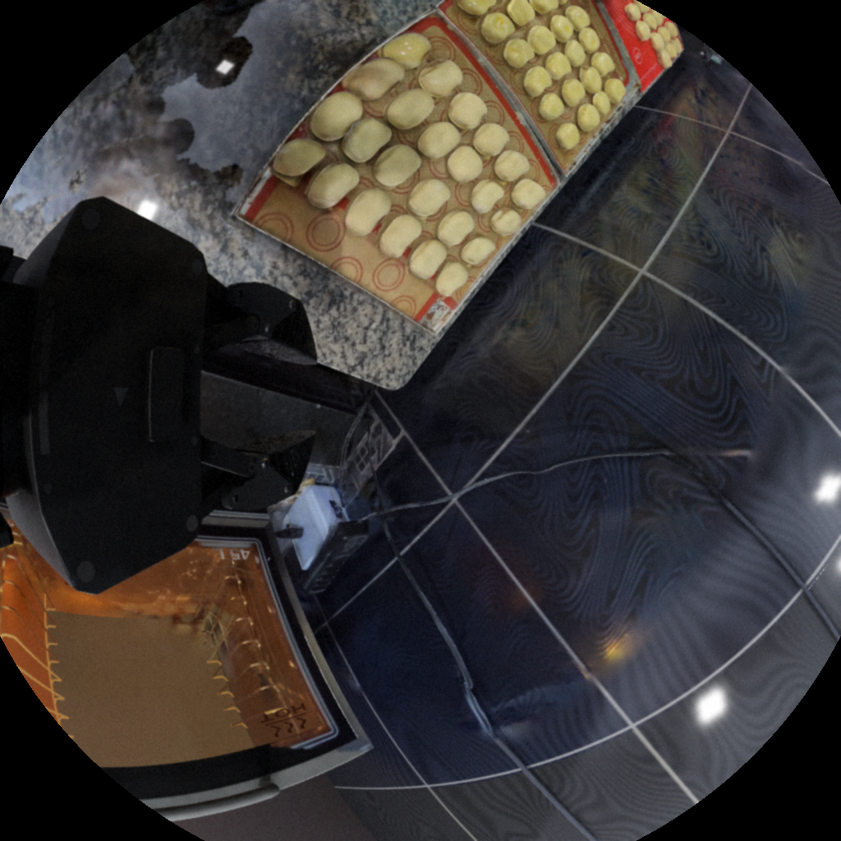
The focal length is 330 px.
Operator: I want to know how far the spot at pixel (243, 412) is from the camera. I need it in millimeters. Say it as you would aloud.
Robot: four hundred fifty-five millimetres
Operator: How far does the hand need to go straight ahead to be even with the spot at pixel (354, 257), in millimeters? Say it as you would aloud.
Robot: one hundred seventy-one millimetres
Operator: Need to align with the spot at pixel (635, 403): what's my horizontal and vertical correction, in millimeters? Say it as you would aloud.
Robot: three hundred twenty-two millimetres to the right / two millimetres down
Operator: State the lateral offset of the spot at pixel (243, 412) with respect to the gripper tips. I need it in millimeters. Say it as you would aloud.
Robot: two hundred thirty-two millimetres to the left
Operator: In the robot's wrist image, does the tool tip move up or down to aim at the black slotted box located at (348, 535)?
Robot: down
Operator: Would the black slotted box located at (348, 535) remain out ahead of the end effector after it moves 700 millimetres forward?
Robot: no
